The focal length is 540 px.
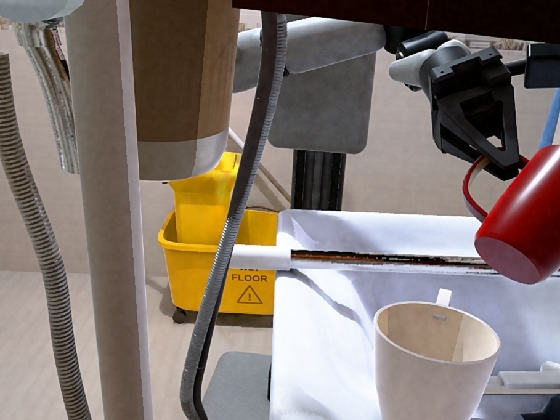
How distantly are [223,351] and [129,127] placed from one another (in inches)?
63.02

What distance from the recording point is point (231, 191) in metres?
1.79

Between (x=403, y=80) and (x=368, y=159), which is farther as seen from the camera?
(x=368, y=159)

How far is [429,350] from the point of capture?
1.373 ft

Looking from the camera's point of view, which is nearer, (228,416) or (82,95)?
(82,95)

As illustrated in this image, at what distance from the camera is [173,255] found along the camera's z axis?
175.8cm

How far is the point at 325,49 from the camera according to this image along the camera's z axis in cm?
63.6

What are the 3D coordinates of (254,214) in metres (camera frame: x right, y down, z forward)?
(-0.095, 0.017, 2.009)

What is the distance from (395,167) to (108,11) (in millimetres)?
1843

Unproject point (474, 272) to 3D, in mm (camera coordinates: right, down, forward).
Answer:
(199, 64, 552)

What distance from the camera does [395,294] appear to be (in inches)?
25.96

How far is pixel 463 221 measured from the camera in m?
0.70

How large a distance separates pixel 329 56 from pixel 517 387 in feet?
1.39

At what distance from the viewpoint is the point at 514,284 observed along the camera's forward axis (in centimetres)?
65.2

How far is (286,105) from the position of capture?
0.88 metres

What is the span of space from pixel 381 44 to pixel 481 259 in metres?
0.27

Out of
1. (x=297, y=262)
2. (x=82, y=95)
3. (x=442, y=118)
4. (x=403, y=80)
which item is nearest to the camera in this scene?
(x=82, y=95)
